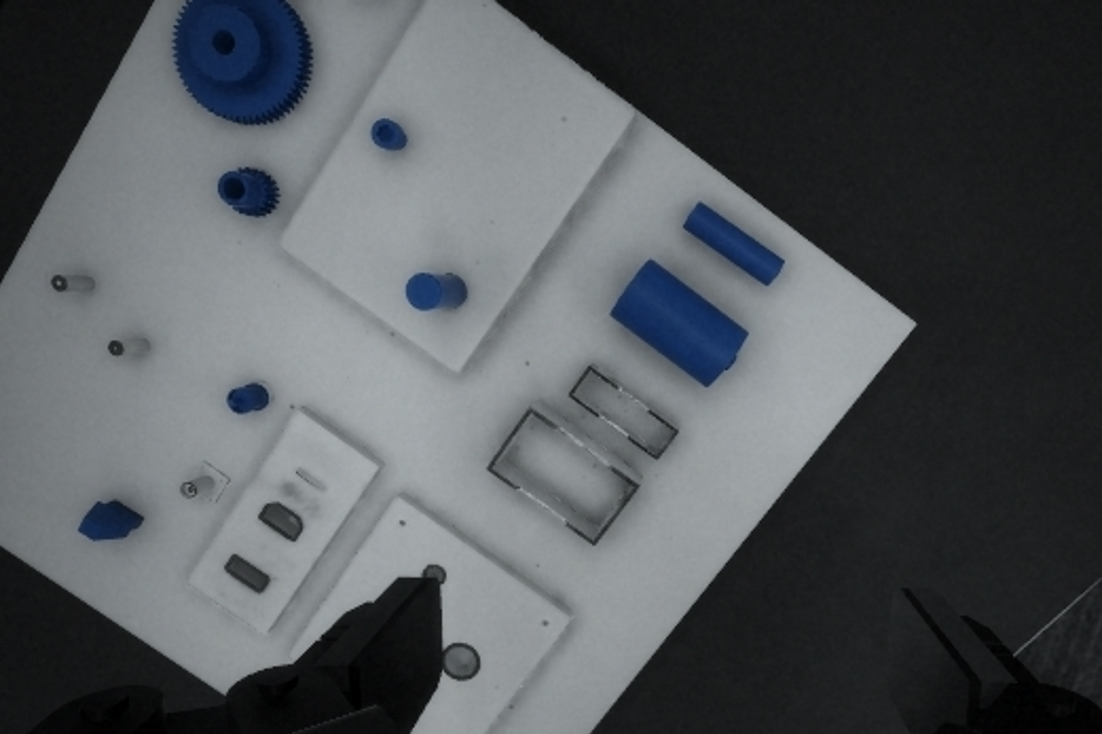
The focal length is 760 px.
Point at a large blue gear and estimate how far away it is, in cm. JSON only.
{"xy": [263, 43], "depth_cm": 34.3}
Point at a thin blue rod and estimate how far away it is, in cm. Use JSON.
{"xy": [737, 242], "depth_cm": 35.2}
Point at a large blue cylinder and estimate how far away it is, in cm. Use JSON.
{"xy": [699, 341], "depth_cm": 34.2}
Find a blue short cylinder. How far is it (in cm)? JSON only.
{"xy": [445, 288], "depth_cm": 33.2}
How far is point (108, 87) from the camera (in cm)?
36.6
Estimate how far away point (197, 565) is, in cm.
39.9
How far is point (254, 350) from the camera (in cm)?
38.6
